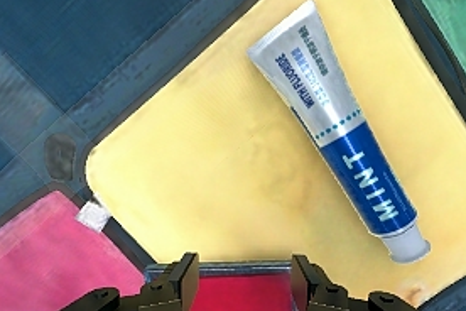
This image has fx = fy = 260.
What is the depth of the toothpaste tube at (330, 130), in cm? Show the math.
Physical size ~ 16.9 cm
Edges: (278, 24), (382, 236)
Size in pixels = sqrt((382 - 278)**2 + (236 - 24)**2) = 236 px
Depth = focal length * physical size / size in pixels = 260 * 16.9 / 236 = 18.6 cm
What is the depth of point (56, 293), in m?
0.23
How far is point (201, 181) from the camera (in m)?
0.22
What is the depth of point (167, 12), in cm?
19.8
